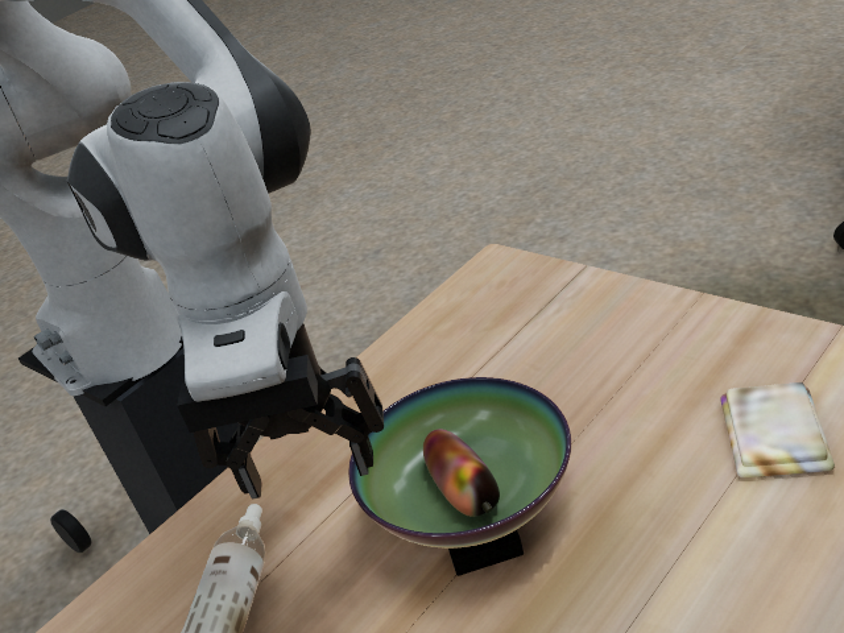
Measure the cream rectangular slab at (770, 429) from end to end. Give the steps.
Actual size ≈ 8.0 cm
Opposite edges: (728, 434), (821, 425)
Apparent size = √((821 − 728)² + (434 − 425)²) = 93 px
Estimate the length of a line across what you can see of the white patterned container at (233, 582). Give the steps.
Actual size ≈ 4.9 cm
Opposite edges: (203, 571), (255, 591)
Apparent size = √((255 − 203)² + (591 − 571)²) = 56 px
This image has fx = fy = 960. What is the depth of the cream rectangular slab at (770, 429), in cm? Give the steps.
Depth = focal length × actual size ÷ apparent size = 960 × 8.0 ÷ 93 = 82.6 cm
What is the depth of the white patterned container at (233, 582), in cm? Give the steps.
Depth = focal length × actual size ÷ apparent size = 960 × 4.9 ÷ 56 = 84.0 cm
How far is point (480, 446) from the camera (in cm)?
90.6
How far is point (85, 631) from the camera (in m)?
0.87
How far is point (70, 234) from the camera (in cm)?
108.5
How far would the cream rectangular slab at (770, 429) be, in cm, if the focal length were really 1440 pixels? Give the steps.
Depth = focal length × actual size ÷ apparent size = 1440 × 8.0 ÷ 93 = 123.9 cm
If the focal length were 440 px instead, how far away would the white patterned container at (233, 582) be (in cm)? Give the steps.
Depth = focal length × actual size ÷ apparent size = 440 × 4.9 ÷ 56 = 38.5 cm
